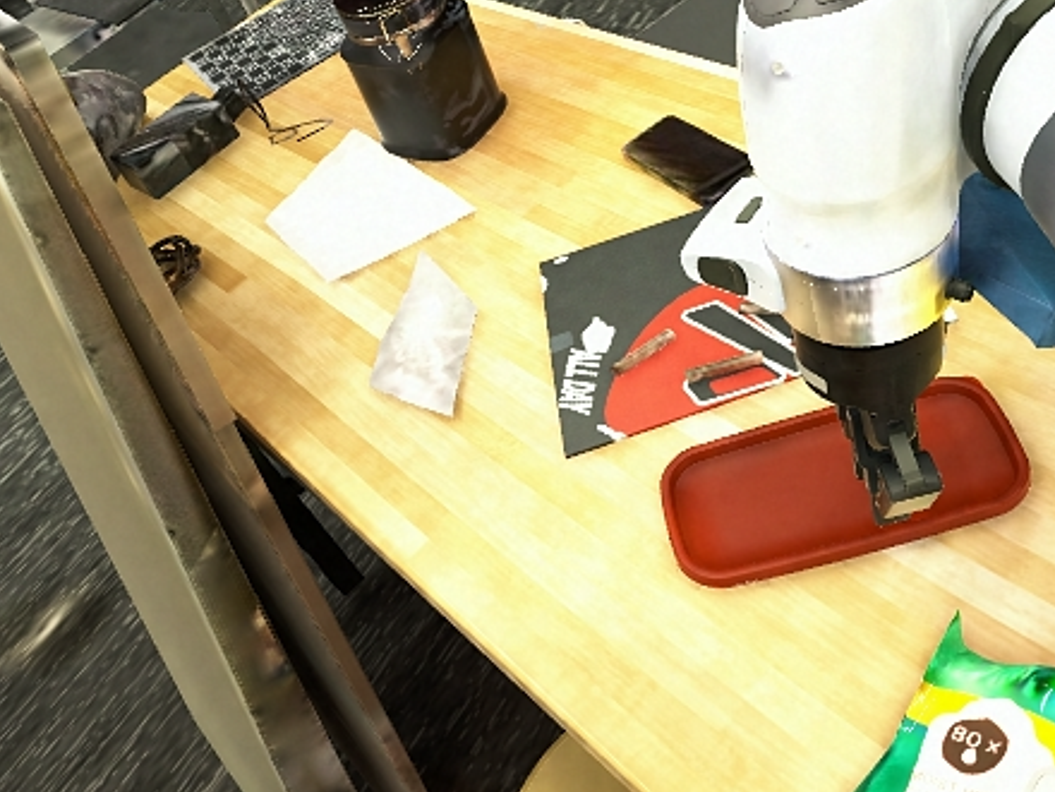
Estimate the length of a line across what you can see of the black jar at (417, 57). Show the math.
Real size ≈ 13.4 cm
Opposite edges: (357, 84), (476, 31)
Size in pixels = √((476 − 357)² + (84 − 31)²) = 130 px
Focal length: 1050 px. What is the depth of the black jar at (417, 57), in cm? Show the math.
Depth = focal length × real size ÷ size in pixels = 1050 × 13.4 ÷ 130 = 108.2 cm
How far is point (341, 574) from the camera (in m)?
1.99
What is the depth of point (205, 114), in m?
1.23
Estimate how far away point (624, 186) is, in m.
1.00
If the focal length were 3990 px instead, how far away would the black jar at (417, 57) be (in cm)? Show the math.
Depth = focal length × real size ÷ size in pixels = 3990 × 13.4 ÷ 130 = 411.3 cm
